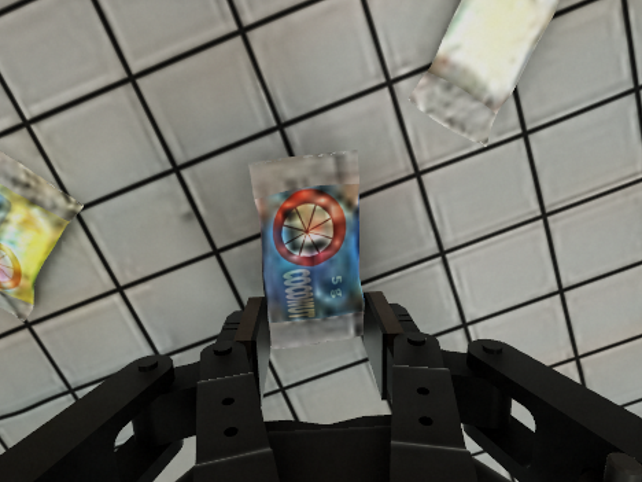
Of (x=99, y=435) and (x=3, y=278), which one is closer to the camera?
(x=99, y=435)

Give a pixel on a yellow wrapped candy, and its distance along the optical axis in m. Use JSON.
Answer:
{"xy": [10, 262], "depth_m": 0.170}

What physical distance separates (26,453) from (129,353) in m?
0.125

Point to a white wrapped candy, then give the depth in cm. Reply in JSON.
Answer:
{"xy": [482, 55], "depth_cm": 15.6}

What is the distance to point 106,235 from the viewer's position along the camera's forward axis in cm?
17.7

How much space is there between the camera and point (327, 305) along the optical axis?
0.150m

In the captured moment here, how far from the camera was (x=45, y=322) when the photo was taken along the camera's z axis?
187 mm

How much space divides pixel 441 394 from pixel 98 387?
77 millimetres

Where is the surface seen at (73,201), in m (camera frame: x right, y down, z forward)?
(-0.104, -0.017, 0.171)

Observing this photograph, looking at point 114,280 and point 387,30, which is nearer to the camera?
point 387,30

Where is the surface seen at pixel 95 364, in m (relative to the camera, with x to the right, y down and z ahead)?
(-0.108, 0.059, 0.195)

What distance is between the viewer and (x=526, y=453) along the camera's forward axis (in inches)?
3.86

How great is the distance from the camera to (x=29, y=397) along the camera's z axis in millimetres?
197

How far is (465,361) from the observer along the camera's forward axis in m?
0.111

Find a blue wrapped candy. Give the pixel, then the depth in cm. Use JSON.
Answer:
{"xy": [325, 217], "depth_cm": 14.1}

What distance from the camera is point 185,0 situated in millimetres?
154

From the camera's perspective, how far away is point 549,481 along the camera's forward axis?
88mm

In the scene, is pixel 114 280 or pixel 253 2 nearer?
pixel 253 2

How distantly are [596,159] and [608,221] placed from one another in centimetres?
2.9

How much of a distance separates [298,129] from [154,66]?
61 mm
